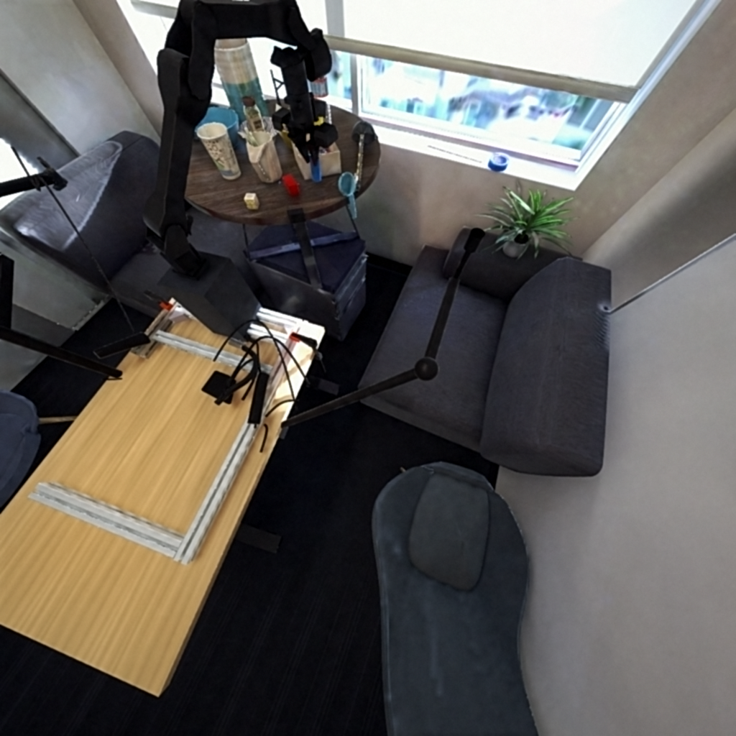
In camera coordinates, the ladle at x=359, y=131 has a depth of 31.6 in.
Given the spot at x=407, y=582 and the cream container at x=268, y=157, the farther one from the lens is the spot at x=407, y=582.
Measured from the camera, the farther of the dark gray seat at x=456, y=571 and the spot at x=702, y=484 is the dark gray seat at x=456, y=571.
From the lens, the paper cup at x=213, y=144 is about 27.0 in away.
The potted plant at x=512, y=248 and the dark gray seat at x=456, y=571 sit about 61.9 in from each other.
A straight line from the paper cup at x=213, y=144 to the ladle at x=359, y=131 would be 18.6 in long.
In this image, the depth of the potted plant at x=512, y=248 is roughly 48.7 in.
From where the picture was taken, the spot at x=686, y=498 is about 20.6 in away.
